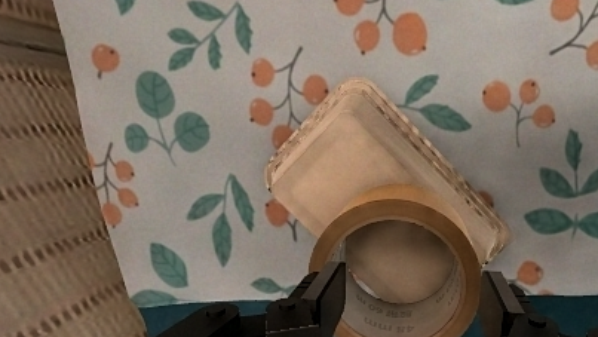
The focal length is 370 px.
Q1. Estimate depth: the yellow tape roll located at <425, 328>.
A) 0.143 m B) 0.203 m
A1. B) 0.203 m

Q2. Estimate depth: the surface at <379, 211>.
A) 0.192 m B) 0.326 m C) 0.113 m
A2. A) 0.192 m

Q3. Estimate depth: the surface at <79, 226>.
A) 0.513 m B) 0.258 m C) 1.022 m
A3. A) 0.513 m

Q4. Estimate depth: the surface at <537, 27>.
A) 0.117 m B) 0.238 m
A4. B) 0.238 m

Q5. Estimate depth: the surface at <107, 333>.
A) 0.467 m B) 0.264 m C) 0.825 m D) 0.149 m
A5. A) 0.467 m

